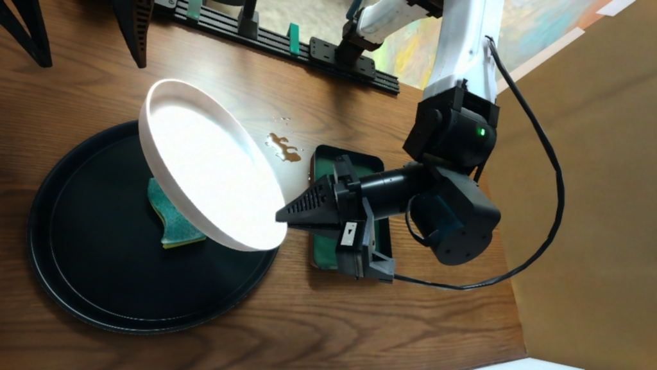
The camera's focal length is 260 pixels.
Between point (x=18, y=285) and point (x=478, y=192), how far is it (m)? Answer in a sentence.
The actual distance between point (x=478, y=192) and point (x=18, y=285) is close to 0.587 m.
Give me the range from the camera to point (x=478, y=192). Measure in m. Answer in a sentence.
Point (x=478, y=192) is at a depth of 0.259 m.
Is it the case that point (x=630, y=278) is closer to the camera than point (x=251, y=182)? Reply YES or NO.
NO.
